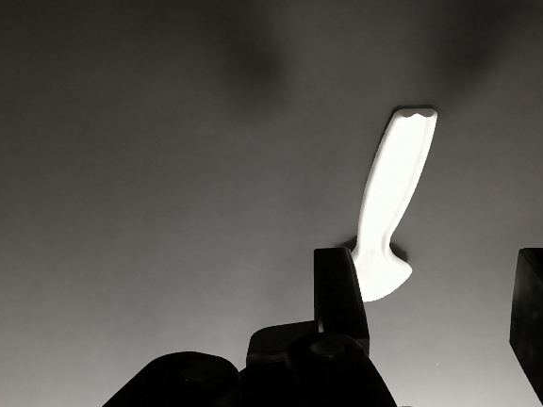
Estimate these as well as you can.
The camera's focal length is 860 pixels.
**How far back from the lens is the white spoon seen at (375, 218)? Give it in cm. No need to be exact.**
25 centimeters

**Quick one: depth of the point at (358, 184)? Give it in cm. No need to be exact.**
23 centimeters

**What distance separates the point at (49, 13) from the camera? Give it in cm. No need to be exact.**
15 centimeters

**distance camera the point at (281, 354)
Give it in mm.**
132 millimeters

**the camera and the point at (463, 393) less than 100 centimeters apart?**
yep

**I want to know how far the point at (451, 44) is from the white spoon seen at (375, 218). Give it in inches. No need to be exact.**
4 inches

